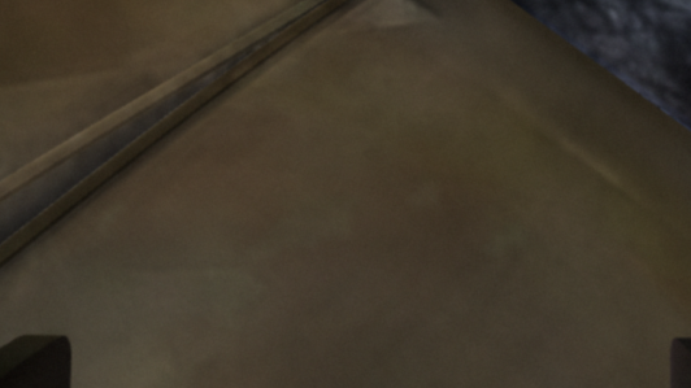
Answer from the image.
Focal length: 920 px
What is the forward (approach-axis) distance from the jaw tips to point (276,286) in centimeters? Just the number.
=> 13.4
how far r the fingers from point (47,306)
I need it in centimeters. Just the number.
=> 15.5
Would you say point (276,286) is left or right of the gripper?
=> left
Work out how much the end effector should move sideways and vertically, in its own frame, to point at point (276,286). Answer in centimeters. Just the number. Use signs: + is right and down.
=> [-3.7, 1.7]
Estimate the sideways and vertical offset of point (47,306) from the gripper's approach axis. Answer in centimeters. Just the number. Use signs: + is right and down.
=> [-9.9, 1.9]
